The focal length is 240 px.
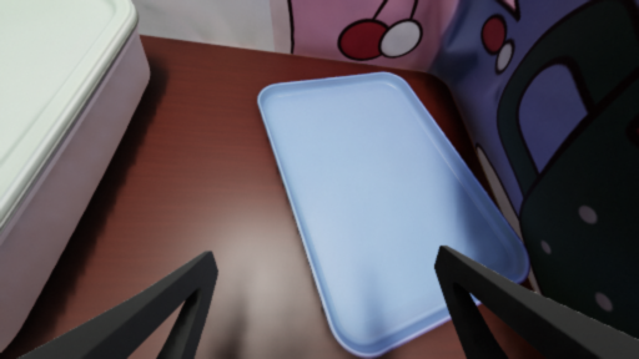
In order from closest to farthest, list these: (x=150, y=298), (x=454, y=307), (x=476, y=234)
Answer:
1. (x=150, y=298)
2. (x=454, y=307)
3. (x=476, y=234)

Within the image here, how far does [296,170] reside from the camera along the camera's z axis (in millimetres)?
267

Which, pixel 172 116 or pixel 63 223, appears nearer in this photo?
pixel 63 223

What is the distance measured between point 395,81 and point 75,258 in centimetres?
41.4

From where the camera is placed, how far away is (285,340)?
7.56 inches

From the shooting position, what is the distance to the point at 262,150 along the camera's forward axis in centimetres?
27.6

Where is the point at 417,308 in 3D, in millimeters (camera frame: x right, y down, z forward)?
(89, 117, 217)

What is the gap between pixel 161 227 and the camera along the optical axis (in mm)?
219

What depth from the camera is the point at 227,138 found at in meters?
0.276

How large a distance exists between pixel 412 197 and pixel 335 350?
0.561 ft

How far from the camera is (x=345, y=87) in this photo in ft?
1.134

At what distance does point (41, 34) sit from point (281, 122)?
0.710ft

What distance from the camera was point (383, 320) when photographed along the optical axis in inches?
8.16

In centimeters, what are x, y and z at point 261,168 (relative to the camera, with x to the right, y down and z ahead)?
(-6.4, -1.2, 26.4)

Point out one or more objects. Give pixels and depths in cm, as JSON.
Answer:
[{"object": "blue tray", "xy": [338, 136], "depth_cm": 30.0}, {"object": "white box", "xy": [53, 217], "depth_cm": 17.2}]

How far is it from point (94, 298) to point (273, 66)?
1.064ft

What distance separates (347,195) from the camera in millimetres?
262

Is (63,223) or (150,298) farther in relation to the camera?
(63,223)
